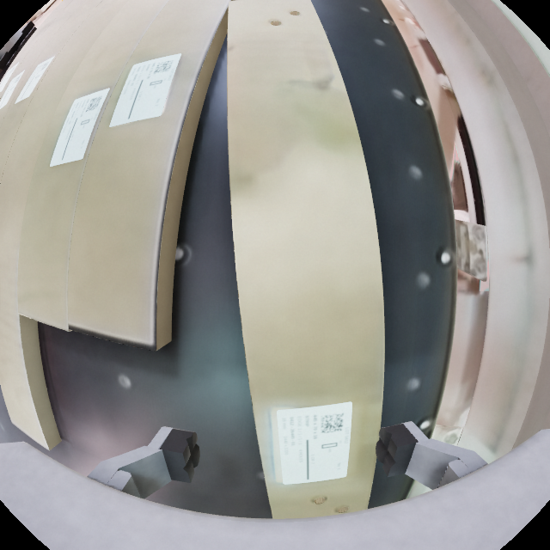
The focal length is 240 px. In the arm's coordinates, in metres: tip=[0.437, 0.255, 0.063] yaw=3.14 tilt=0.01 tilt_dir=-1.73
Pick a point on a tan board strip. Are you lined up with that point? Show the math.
Tan board strip: at (283, 203)
Where the gripper would land: (286, 413)
Gap right in the image ≈ -0.002 m
Gap up in the image ≈ 0.106 m
Image right, in the arm's axes = (cos(yaw), sin(yaw)) = (cos(3.14), sin(3.14)) = (-1.000, 0.002)
Image up, in the arm's axes = (-sin(yaw), cos(yaw)) = (-0.002, -1.000)
Move = gap right × image right + gap up × image up = -0.002 × (-1.000, 0.002) + 0.106 × (-0.002, -1.000) = (0.002, -0.106) m
Target = tip + move = (0.437, 0.255) + (0.002, -0.106) = (0.439, 0.149) m
Length of the move = √(0.002² + (-0.106)²) = 0.106 m
Lined up (within 0.02 m)? 0.106 ≥ 0.02, so no
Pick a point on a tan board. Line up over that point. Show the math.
Tan board: at (43, 253)
Where the gripper would land: (286, 413)
Gap right in the image ≈ -0.163 m
Gap up in the image ≈ 0.087 m
Image right, in the arm's axes = (cos(yaw), sin(yaw)) = (cos(3.14), sin(3.14)) = (-1.000, 0.002)
Image up, in the arm's axes = (-sin(yaw), cos(yaw)) = (-0.002, -1.000)
Move = gap right × image right + gap up × image up = -0.163 × (-1.000, 0.002) + 0.087 × (-0.002, -1.000) = (0.163, -0.087) m
Target = tip + move = (0.437, 0.255) + (0.163, -0.087) = (0.600, 0.168) m
Length of the move = √(0.163² + (-0.087)²) = 0.185 m
Lined up before moving (within 0.02 m)? 0.185 ≥ 0.02, so no
